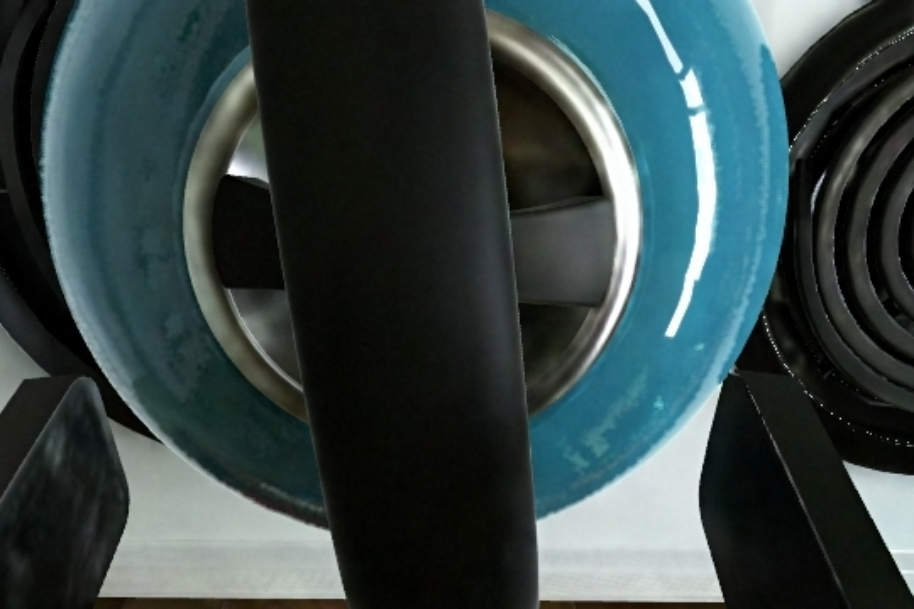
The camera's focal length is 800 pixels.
Q1. Please find the distance between the point at [858, 418] and the gripper's fingertips.
A1. Looks like 27.8 cm.

Q2. Which direction, left or right, aligns the end effector with the point at [584, 175]?
A2. Right, as far as I can tell.

Q3. Where's the point at [273, 127] relative to the claw, left or right?
A3. Left, that's it.

Q4. What's the horizontal offset of the blue kettle at [349, 170] from the tool tip in this view?
A4. 0.6 cm to the left to line up with the blue kettle at [349, 170].

Q5. What's the distance to the blue kettle at [349, 170] from the camera position?
A5. 8.7 cm or so.

Q6. How far forward, along the gripper's axis, is the point at [584, 175] from the tips of the jaws?
A6. 7.6 cm in the pointing direction.

Q7. How far ahead of the fingertips, along the approach axis, is the point at [273, 127]?
A7. Still 1.2 cm.

